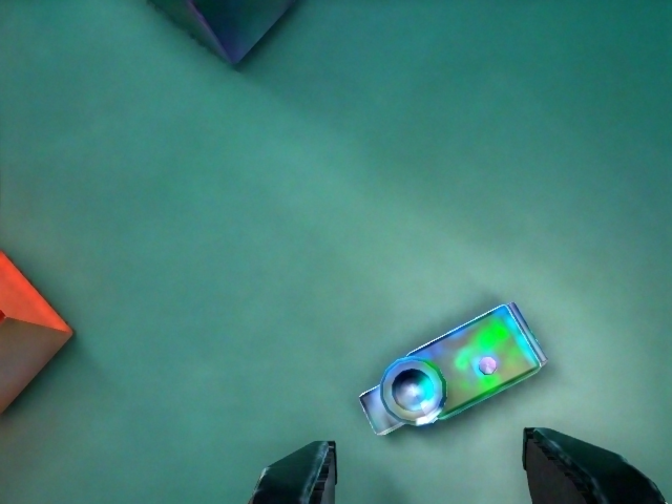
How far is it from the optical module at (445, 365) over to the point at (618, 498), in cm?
5.2
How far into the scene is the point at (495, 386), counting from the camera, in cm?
11.6
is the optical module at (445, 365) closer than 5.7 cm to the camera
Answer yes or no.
no
